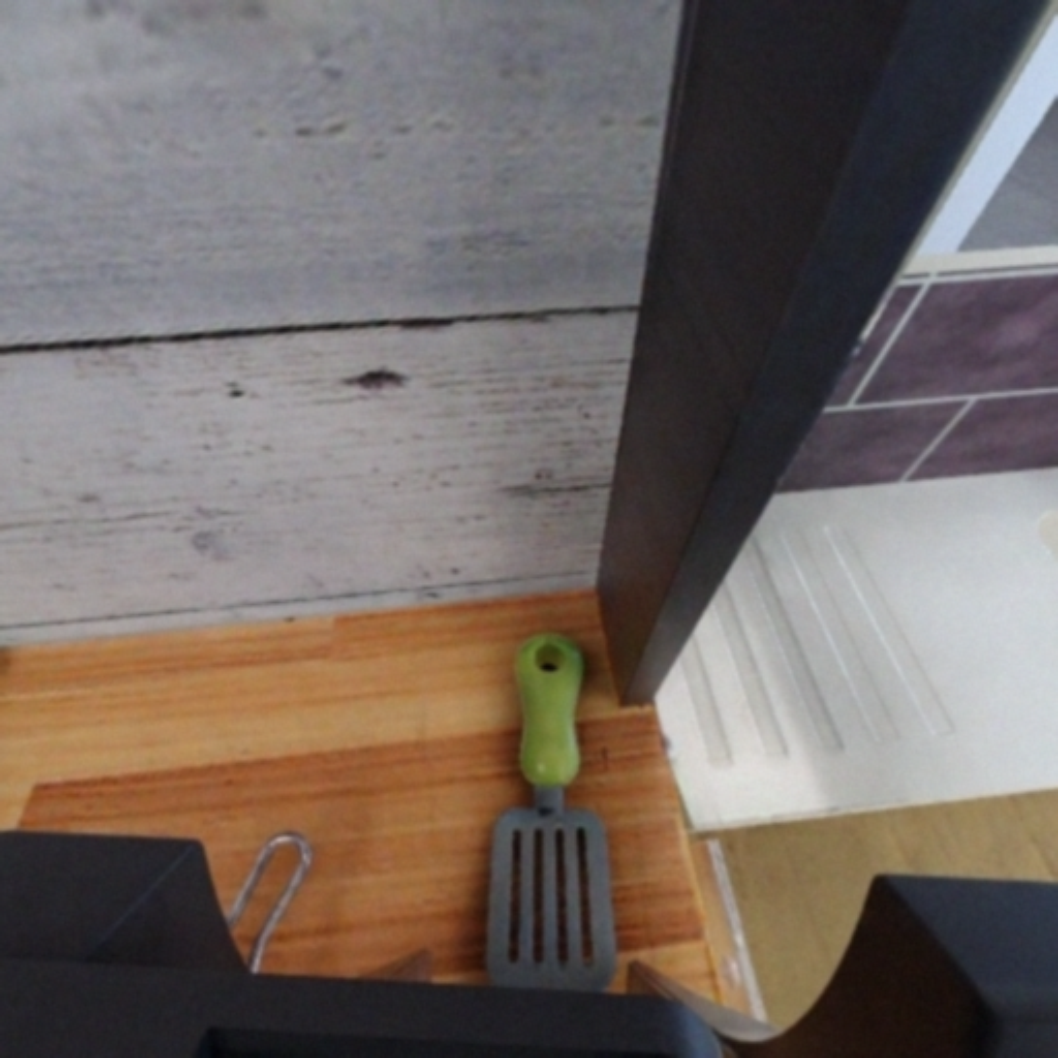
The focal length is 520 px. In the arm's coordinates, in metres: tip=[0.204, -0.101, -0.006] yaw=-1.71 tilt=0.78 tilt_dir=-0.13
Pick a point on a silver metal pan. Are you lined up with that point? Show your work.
Silver metal pan: at (279, 837)
Going straight down, the gripper lands at: (529, 970)
Gap right in the picture: about -0.066 m
Gap up in the picture: about 0.025 m
Picture right, in the arm's axes = (cos(yaw), sin(yaw)) = (cos(-1.71), sin(-1.71)) = (-0.139, -0.990)
Picture up, in the arm's axes = (-sin(yaw), cos(yaw)) = (0.990, -0.139)
Move = gap right * picture right + gap up * picture up = -0.066 * (-0.139, -0.990) + 0.025 * (0.990, -0.139) = (0.034, 0.062) m
Goal = tip + move = (0.204, -0.101) + (0.034, 0.062) = (0.238, -0.039) m
Distance to move = sqrt(0.034^2 + 0.062^2) = 0.071 m
Lined up (within 0.02 m)? 0.071 >= 0.02, so no
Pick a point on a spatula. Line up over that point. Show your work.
Spatula: at (540, 742)
Going straight down, the gripper lands at: (529, 970)
Gap right in the picture: about 0.002 m
Gap up in the picture: about 0.053 m
Picture right, in the arm's axes = (cos(yaw), sin(yaw)) = (cos(-1.71), sin(-1.71)) = (-0.139, -0.990)
Picture up, in the arm's axes = (-sin(yaw), cos(yaw)) = (0.990, -0.139)
Move = gap right * picture right + gap up * picture up = 0.002 * (-0.139, -0.990) + 0.053 * (0.990, -0.139) = (0.052, -0.009) m
Goal = tip + move = (0.204, -0.101) + (0.052, -0.009) = (0.256, -0.110) m
Distance to move = sqrt(0.052^2 + (-0.009)^2) = 0.053 m
Lined up to begin with (within 0.02 m)? 0.053 >= 0.02, so no
